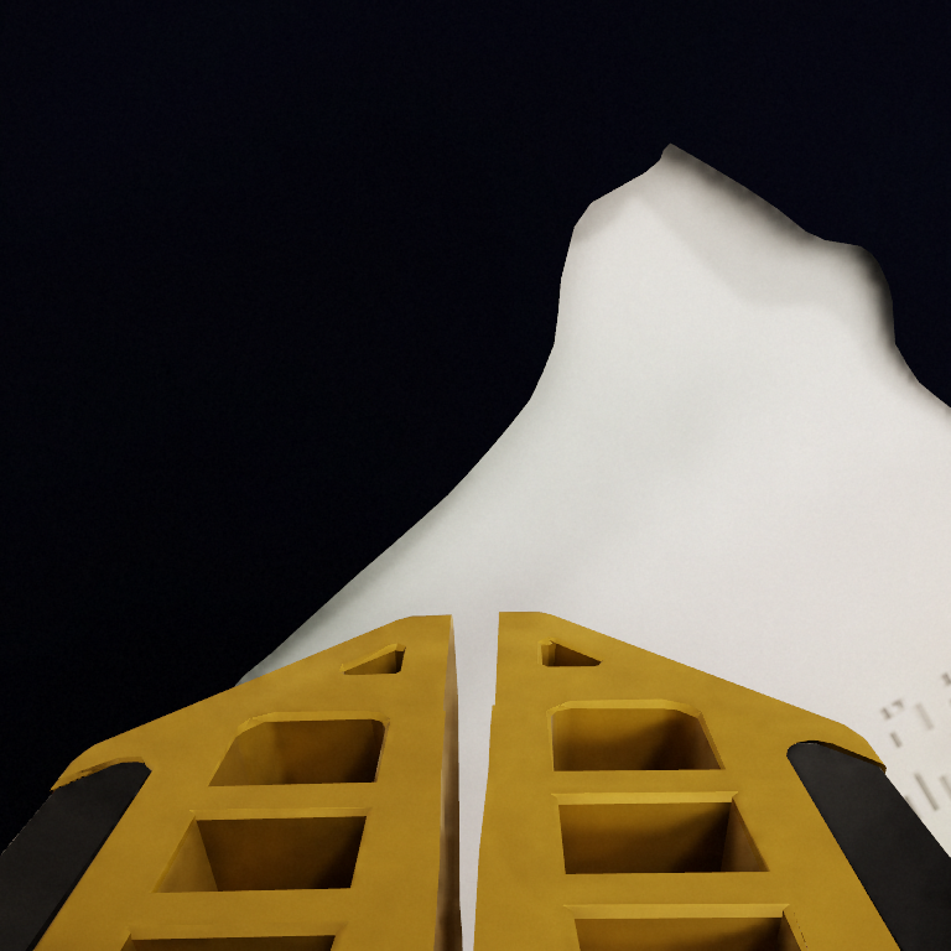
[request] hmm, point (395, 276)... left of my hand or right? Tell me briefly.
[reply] Going by the photo, left.
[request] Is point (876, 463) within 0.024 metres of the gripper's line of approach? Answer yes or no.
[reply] no
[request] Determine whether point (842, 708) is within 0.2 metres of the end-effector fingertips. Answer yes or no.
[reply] yes
